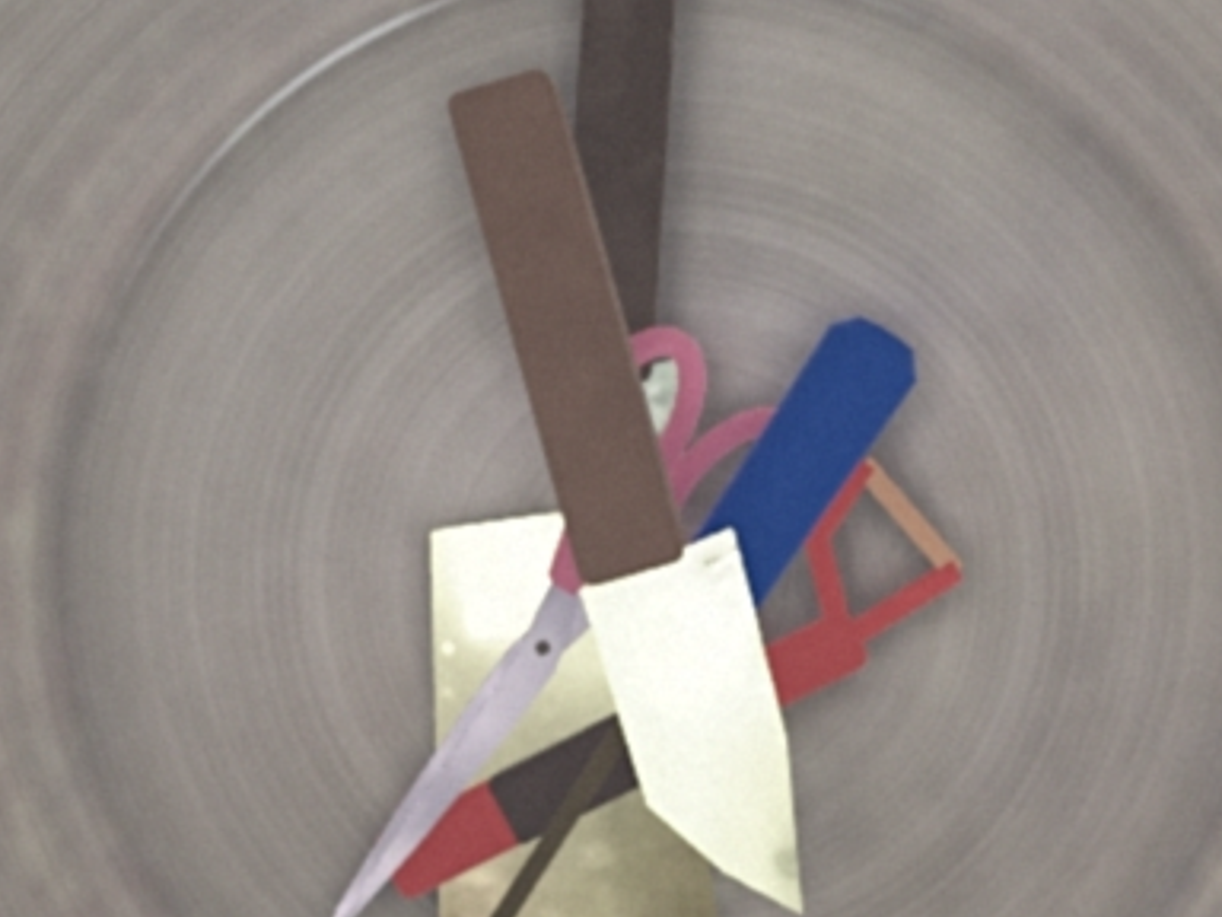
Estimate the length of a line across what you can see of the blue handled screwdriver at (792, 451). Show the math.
Real size ≈ 2.6 cm
Edges: (761, 430), (843, 487)
Apparent size = √((843 - 761)² + (487 - 430)²) = 100 px
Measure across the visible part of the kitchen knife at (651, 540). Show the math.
Real size ≈ 21.5 cm
Edges: (521, 73), (747, 884)
Apparent size = √((747 - 521)² + (884 - 73)²) = 842 px
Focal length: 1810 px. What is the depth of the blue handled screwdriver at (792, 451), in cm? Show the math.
Depth = focal length × real size / apparent size = 1810 × 2.6 / 100 = 47.1 cm
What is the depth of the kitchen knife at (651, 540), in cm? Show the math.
Depth = focal length × real size / apparent size = 1810 × 21.5 / 842 = 46.2 cm
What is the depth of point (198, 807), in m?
0.510
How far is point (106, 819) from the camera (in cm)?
50.5
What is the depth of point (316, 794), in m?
0.511
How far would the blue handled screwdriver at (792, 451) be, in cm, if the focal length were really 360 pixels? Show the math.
Depth = focal length × real size / apparent size = 360 × 2.6 / 100 = 9.4 cm
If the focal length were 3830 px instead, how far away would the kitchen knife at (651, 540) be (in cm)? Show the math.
Depth = focal length × real size / apparent size = 3830 × 21.5 / 842 = 97.8 cm
